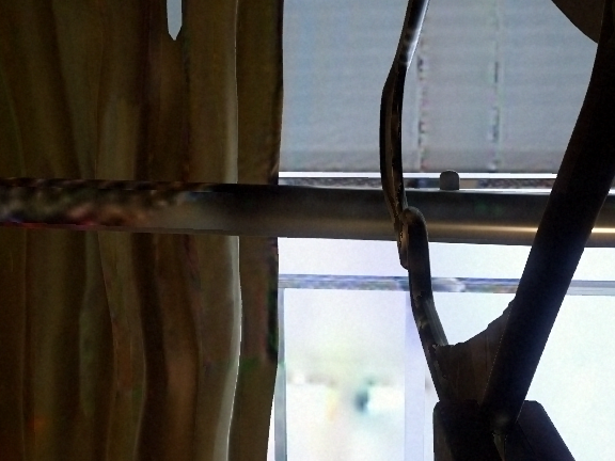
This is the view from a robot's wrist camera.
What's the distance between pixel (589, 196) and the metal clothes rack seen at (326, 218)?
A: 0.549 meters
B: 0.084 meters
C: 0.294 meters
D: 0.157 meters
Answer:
C: 0.294 meters
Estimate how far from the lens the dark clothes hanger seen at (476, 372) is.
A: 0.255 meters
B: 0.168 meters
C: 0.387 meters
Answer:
B: 0.168 meters
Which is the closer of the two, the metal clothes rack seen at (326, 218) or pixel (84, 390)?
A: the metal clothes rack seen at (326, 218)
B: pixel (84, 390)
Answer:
A: the metal clothes rack seen at (326, 218)
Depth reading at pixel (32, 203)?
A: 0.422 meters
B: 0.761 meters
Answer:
A: 0.422 meters
